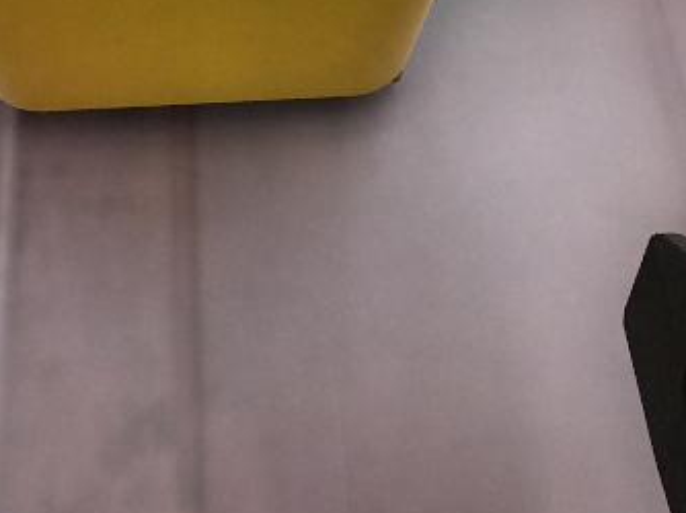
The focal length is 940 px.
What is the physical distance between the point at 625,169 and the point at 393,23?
51mm

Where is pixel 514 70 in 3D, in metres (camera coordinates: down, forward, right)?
(-0.033, 0.168, 0.030)

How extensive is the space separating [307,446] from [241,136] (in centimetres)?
5.3

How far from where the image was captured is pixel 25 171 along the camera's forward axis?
0.513ft

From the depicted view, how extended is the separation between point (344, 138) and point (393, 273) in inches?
1.01

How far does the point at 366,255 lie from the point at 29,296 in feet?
0.180

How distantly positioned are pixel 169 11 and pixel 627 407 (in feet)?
0.291

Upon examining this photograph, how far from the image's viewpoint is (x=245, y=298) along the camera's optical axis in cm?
15.1

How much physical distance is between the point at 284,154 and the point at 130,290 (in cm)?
3.5

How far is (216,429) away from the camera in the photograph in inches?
5.63

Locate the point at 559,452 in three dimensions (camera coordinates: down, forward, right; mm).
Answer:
(28, 145, 31)

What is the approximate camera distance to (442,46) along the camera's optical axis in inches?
6.66

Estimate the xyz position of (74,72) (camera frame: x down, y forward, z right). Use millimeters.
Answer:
(-28, 140, -41)

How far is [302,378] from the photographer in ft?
0.481

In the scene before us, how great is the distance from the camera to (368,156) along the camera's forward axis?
161 mm

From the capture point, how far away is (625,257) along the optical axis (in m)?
0.157

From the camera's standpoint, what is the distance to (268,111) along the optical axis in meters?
0.163

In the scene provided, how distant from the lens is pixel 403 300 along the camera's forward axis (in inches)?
5.99
